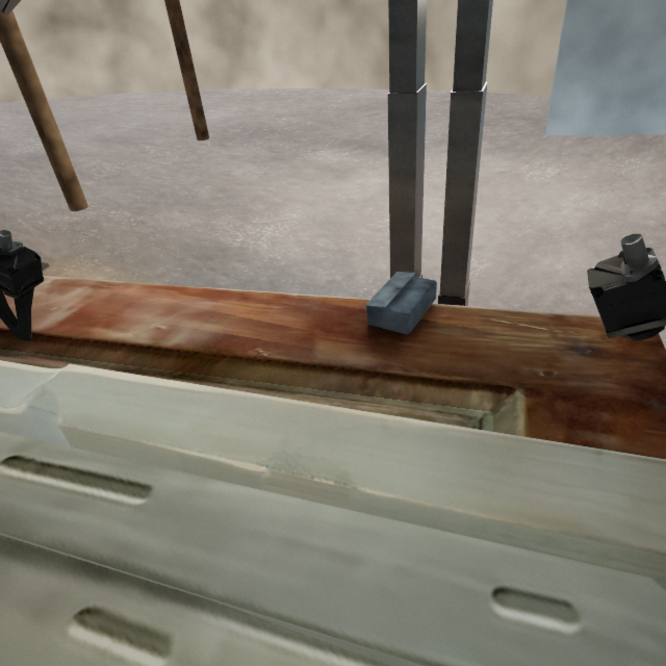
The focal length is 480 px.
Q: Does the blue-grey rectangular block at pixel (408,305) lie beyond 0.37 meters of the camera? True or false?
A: true
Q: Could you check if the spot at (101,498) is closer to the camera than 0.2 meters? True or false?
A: false
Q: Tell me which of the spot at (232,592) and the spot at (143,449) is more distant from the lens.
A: the spot at (143,449)
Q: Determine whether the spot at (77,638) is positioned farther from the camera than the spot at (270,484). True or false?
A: false
